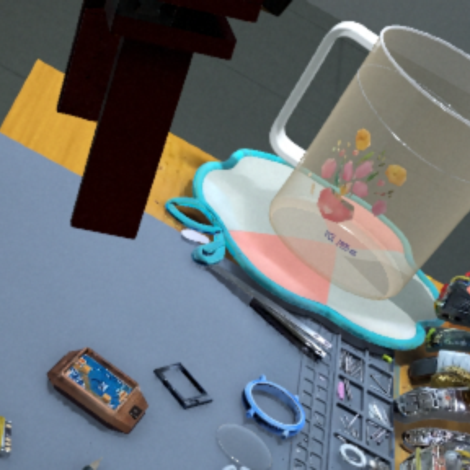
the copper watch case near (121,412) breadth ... 6 cm
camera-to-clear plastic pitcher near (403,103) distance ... 97 cm
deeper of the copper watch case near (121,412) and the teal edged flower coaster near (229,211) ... the teal edged flower coaster
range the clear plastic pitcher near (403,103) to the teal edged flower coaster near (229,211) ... 15 cm
